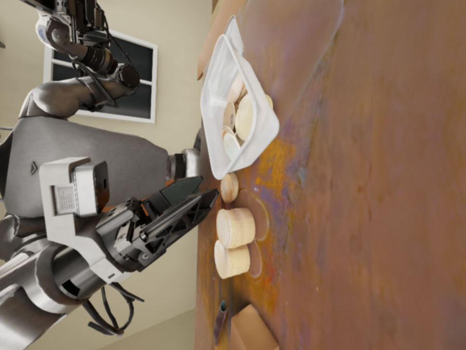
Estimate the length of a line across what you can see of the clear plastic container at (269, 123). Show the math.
Real size ≈ 16.3 cm
Edges: (225, 35), (248, 166)
Size in pixels = √((248 − 225)² + (166 − 35)²) = 133 px
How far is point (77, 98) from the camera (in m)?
0.37
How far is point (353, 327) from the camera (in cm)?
11.0
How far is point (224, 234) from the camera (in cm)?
21.0
